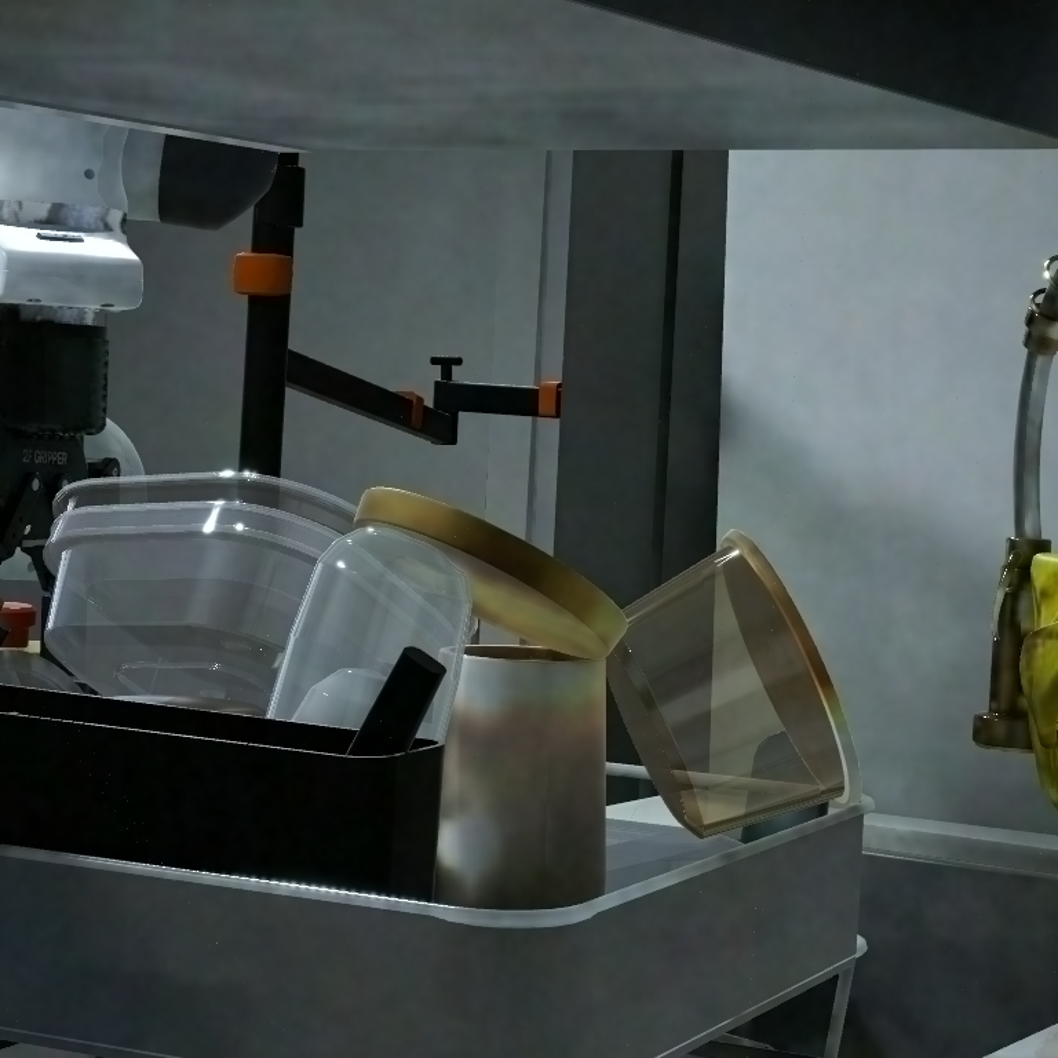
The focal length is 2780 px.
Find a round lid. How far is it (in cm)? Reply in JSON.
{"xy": [509, 604], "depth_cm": 98.5}
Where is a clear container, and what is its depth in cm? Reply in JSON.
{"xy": [726, 723], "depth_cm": 103.4}
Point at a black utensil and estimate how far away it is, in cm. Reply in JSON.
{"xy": [419, 692], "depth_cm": 84.1}
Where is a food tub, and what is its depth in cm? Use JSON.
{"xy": [135, 489], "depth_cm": 114.1}
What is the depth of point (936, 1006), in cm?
184.4
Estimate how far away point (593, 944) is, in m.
0.84
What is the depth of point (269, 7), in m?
0.65
